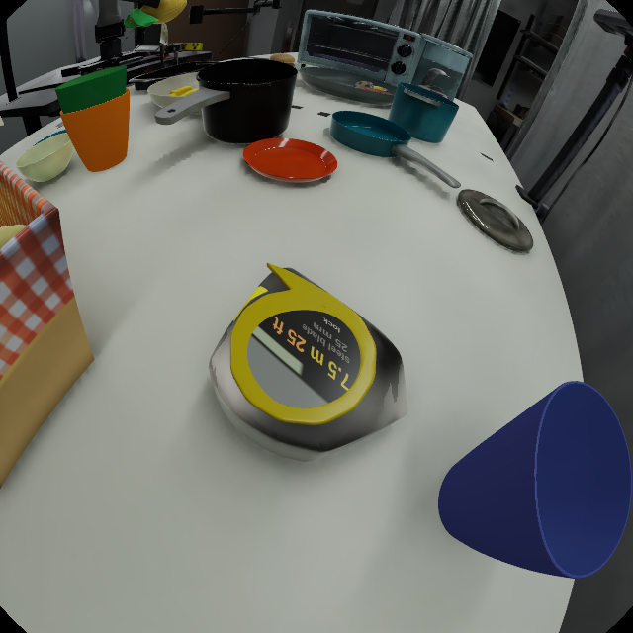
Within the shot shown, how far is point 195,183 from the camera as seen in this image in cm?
23.6

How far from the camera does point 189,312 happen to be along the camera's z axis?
16.3 centimetres

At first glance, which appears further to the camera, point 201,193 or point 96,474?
point 201,193

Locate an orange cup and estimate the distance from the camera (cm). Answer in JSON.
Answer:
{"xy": [107, 141], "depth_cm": 20.8}

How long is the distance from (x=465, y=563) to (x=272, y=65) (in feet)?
1.632

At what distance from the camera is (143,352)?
143 mm

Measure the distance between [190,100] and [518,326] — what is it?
0.358 m

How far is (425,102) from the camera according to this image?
0.354 metres

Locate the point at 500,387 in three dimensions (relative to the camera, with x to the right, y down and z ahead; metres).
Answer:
(0.126, 0.048, 0.171)

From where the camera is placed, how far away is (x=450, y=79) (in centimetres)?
58.7

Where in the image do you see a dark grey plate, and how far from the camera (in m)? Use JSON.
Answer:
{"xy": [323, 81], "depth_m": 0.459}

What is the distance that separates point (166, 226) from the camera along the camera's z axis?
7.86 inches

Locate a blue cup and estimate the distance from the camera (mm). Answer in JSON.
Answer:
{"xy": [552, 454], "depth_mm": 106}

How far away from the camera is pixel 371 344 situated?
0.118 metres

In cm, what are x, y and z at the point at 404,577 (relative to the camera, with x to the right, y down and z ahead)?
(4.2, 12.6, 9.9)

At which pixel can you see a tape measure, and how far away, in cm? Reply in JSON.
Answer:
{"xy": [326, 364], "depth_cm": 10.9}

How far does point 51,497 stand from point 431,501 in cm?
19.7

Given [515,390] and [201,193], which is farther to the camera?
[201,193]

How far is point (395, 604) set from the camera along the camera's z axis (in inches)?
3.54

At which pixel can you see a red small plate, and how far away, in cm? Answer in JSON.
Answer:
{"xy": [287, 165], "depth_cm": 27.4}

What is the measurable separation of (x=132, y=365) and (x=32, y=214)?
0.095 meters

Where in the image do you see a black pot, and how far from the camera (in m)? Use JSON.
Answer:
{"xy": [241, 114], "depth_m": 0.251}

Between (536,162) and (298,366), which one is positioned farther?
(536,162)
